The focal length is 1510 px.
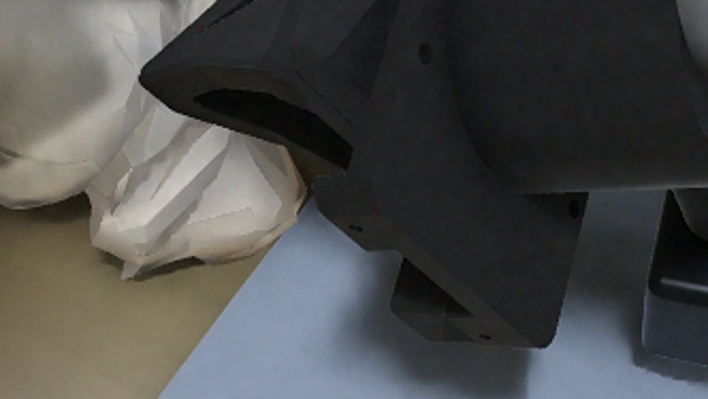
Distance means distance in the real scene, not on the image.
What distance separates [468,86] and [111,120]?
10.7 cm

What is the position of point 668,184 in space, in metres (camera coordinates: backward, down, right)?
(-0.269, -0.003, 0.056)

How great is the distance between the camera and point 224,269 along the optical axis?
37.6 cm

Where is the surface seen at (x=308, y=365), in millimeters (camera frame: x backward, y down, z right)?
(-367, 40, -11)

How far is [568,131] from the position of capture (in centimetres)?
26.1

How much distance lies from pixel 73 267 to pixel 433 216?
135 millimetres

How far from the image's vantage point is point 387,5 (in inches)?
11.01

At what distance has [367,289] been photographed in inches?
14.81

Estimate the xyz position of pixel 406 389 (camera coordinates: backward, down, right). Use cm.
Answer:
(-36.8, 4.6, 1.3)

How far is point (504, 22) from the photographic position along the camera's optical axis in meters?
0.262

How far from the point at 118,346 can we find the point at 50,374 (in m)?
0.017

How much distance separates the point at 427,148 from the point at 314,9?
0.037m

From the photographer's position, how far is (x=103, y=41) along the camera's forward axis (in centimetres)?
34.5

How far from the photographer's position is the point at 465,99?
26.9cm

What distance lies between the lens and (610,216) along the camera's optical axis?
39.3 cm

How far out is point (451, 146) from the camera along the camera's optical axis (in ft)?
0.884
